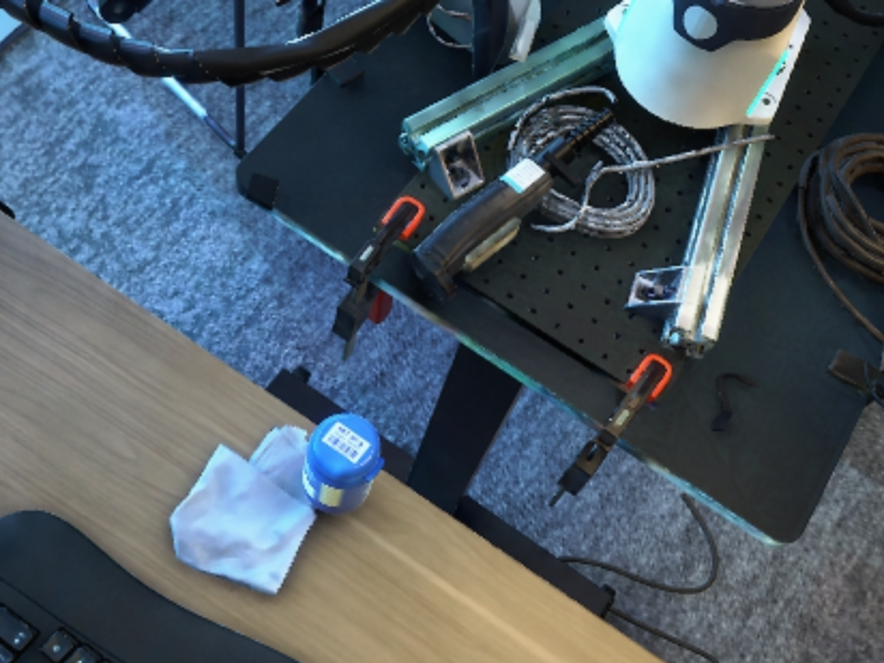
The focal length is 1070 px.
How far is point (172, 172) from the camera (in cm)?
186.1
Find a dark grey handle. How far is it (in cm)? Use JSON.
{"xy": [430, 262], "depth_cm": 92.5}
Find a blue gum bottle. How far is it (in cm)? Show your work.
Position in the image: (342, 477)
Opposite edges: (306, 446), (373, 479)
Size in the image = √((373 - 306)² + (479 - 446)²) = 75 px
Physical size ≈ 5.6 cm
Depth = focal length · physical size / size in the image = 1070 · 5.6 / 75 = 79.9 cm
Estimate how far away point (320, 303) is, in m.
1.797
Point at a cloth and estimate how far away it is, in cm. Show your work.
Position in the image: (245, 505)
Opposite edges: (213, 574), (291, 424)
Size in the image = √((291 - 213)² + (574 - 424)²) = 169 px
Physical size ≈ 14.1 cm
Depth = focal length · physical size / size in the image = 1070 · 14.1 / 169 = 89.3 cm
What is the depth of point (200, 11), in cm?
201.1
